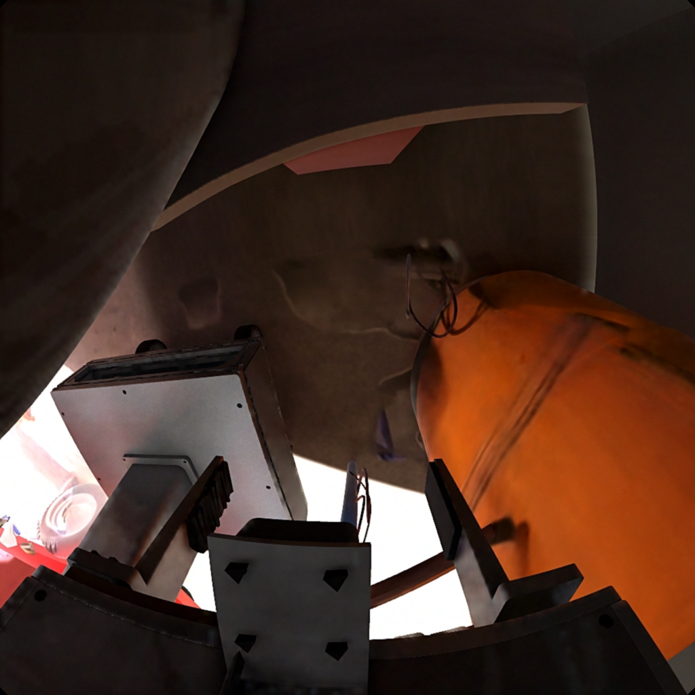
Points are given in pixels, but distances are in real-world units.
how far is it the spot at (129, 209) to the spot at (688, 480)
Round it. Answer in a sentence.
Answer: The spot at (129, 209) and the spot at (688, 480) sit about 39 cm from each other.
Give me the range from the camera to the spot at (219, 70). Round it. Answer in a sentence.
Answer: The distance from the camera to the spot at (219, 70) comes out to 11 cm.
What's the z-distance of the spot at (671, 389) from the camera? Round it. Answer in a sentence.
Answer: The distance from the camera to the spot at (671, 389) is 24 cm.
